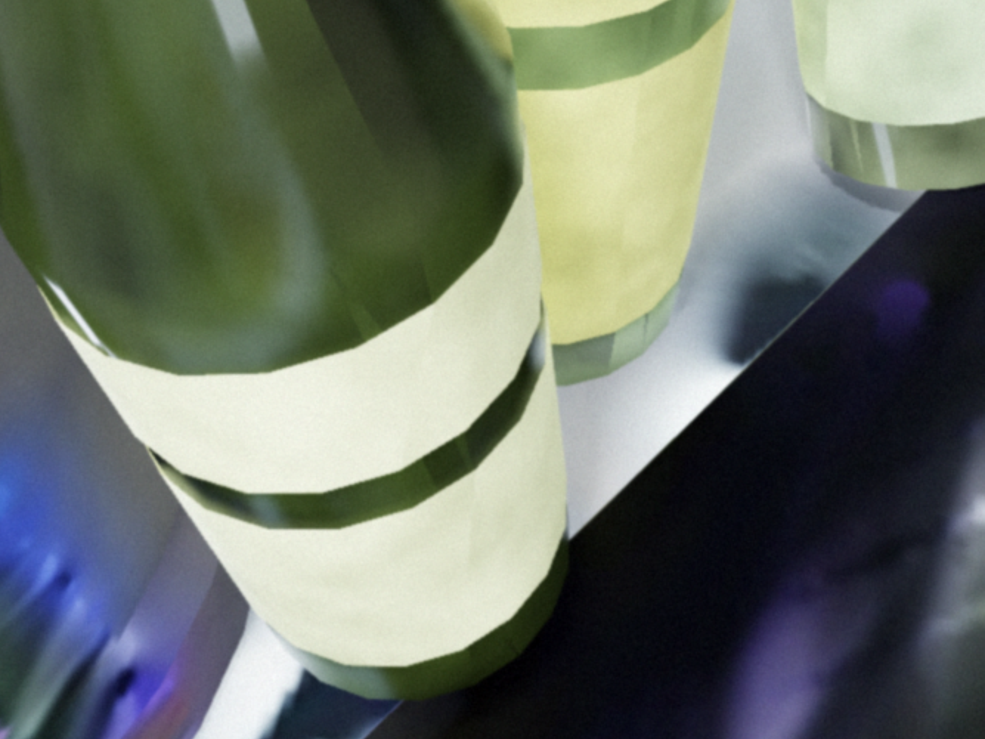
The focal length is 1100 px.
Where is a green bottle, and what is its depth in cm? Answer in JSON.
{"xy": [361, 396], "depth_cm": 14.3}
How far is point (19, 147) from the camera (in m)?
0.124
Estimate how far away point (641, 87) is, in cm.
19.9
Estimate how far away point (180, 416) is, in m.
0.147
